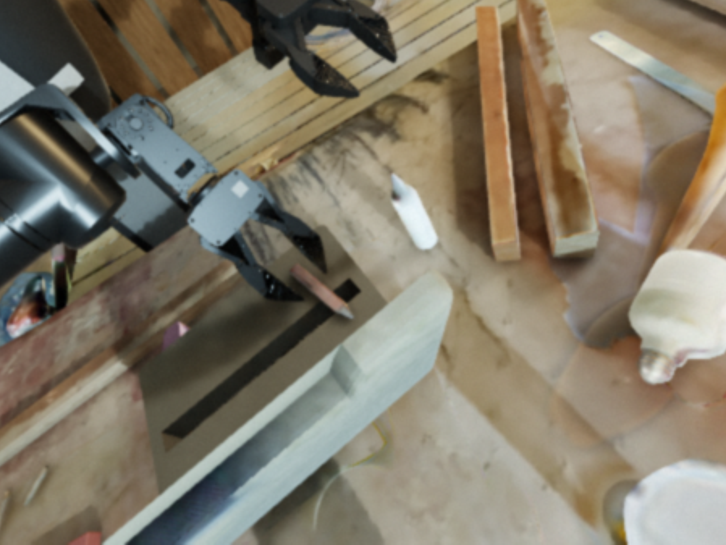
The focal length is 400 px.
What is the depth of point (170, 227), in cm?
90.1
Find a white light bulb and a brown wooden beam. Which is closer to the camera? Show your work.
White light bulb: at (692, 295), depth: about 35.4 cm
Brown wooden beam: at (565, 181), depth: about 49.3 cm
Depths: 35.4 < 49.3
Answer: white light bulb
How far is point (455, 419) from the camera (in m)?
0.43
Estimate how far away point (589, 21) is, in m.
0.71
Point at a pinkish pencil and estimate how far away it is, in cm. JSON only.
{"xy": [343, 311], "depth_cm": 47.9}
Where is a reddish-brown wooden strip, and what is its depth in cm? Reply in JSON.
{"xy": [502, 238], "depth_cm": 49.1}
